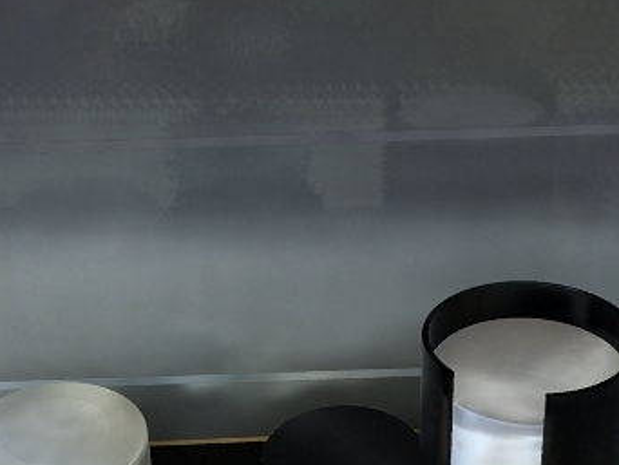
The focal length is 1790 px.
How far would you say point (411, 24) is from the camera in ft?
1.986

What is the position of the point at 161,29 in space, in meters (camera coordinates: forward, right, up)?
(0.603, -0.050, 0.068)

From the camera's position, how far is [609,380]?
1.812 ft

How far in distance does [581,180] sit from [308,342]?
119 mm

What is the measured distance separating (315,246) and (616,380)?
0.140 meters

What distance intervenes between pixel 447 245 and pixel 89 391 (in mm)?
140

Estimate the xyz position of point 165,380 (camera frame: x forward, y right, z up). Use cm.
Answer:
(68.0, -5.5, -5.6)

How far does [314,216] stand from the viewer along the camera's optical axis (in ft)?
2.114

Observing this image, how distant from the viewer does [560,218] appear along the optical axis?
64.9cm

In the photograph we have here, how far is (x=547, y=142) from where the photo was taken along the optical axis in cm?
63.2

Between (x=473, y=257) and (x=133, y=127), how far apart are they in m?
0.134

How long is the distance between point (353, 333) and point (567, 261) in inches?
3.27

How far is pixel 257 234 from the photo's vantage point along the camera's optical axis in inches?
25.49

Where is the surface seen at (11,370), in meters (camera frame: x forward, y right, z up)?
(0.675, -0.113, -0.052)

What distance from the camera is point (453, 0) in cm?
60.1

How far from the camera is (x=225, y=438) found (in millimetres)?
667

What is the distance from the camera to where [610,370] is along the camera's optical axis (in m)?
0.580
